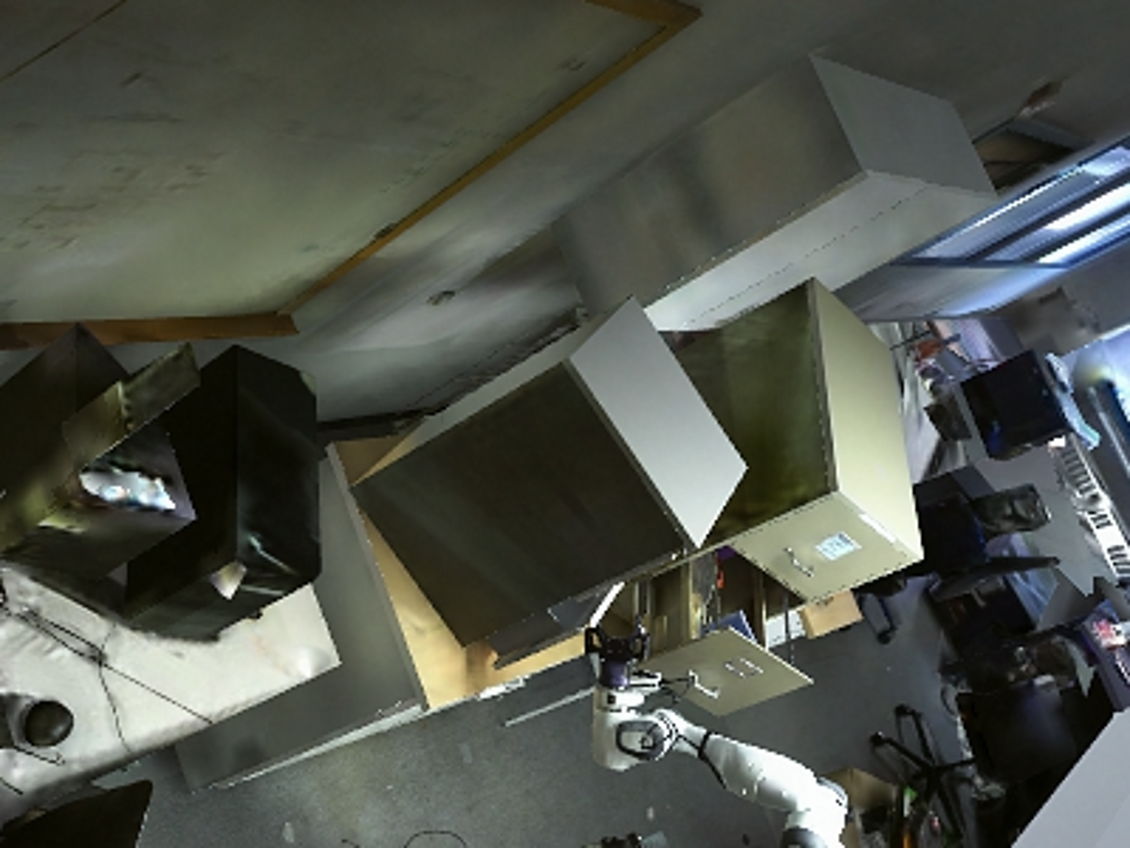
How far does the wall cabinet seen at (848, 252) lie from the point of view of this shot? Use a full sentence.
The range from the camera to the wall cabinet seen at (848, 252) is 3.48 m.
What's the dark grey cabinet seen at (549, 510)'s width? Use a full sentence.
The dark grey cabinet seen at (549, 510) is approximately 0.77 m in width.
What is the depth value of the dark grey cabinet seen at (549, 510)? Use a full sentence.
The image puts the dark grey cabinet seen at (549, 510) at a depth of 2.83 m.
